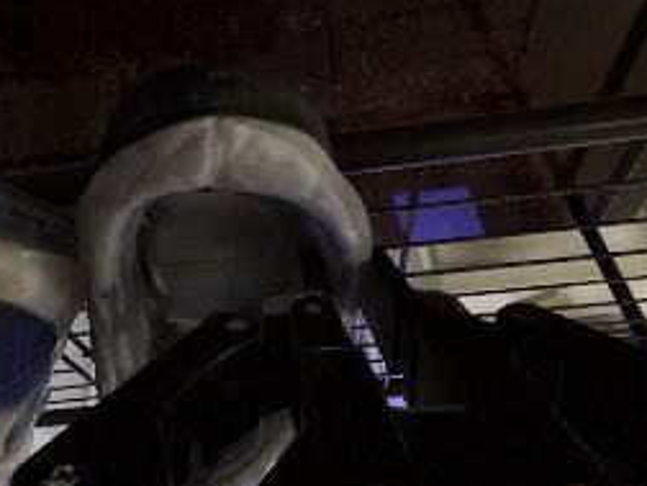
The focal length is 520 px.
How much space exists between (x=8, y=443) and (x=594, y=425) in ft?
0.486

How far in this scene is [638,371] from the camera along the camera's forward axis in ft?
0.361

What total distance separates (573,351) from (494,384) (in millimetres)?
30

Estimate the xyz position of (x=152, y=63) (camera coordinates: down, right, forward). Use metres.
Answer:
(-0.114, -0.108, 0.308)

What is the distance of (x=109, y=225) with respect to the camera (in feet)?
0.430

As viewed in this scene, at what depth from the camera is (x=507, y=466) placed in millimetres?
84

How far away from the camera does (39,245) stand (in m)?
0.151

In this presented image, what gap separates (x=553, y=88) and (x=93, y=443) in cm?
37.9

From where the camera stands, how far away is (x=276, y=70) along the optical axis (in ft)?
1.075

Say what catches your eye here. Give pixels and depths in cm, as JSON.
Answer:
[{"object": "black shoe rack", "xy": [458, 135], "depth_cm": 18.2}]

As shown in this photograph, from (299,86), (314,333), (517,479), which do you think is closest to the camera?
(517,479)

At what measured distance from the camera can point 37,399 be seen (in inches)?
6.46

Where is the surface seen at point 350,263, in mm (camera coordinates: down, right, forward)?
(5, 7, 151)

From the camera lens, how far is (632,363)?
11.2 centimetres

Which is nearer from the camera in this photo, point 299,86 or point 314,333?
point 314,333

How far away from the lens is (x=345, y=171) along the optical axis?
0.185m

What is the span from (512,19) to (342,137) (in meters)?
0.201
